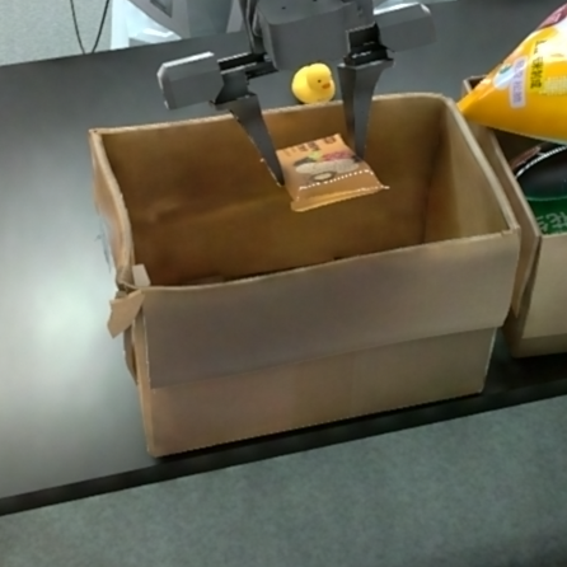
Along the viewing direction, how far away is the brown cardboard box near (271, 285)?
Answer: The brown cardboard box near (271, 285) sits about 60.5 cm away.
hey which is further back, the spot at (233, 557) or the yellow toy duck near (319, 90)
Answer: I'd go with the spot at (233, 557).
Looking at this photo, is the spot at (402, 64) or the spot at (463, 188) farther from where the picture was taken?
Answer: The spot at (402, 64), I'd say.
